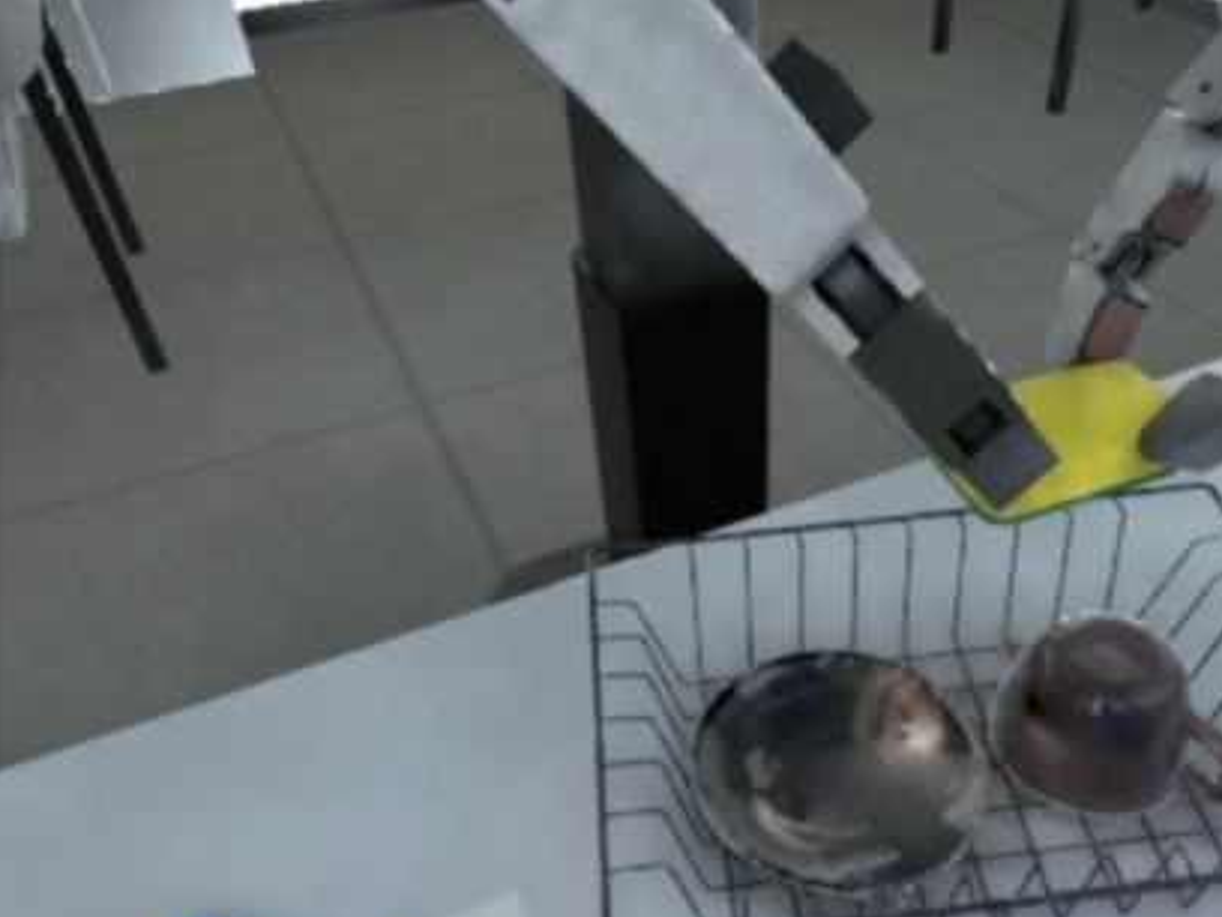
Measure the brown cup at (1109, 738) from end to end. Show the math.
Real span ≈ 10.6 cm
Opposite edges: (1042, 632), (1153, 808)
Span in the image = √((1153 − 1042)² + (808 − 632)²) = 208 px
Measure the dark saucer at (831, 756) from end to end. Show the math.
Real span ≈ 15.6 cm
Opposite edges: (689, 774), (990, 774)
Span in the image = 990 − 689 = 301 px
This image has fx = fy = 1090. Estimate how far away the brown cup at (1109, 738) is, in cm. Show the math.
Distance = focal length × real span ÷ span in the image = 1090 × 10.6 ÷ 208 = 55.5 cm
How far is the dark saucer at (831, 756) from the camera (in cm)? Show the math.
Distance = focal length × real span ÷ span in the image = 1090 × 15.6 ÷ 301 = 56.5 cm
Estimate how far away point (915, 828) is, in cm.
55.5
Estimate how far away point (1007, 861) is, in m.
0.559
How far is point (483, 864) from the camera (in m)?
0.567
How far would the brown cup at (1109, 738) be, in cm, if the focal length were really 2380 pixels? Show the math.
Distance = focal length × real span ÷ span in the image = 2380 × 10.6 ÷ 208 = 121.3 cm
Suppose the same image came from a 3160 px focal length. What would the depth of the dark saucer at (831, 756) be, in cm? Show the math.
Distance = focal length × real span ÷ span in the image = 3160 × 15.6 ÷ 301 = 163.8 cm
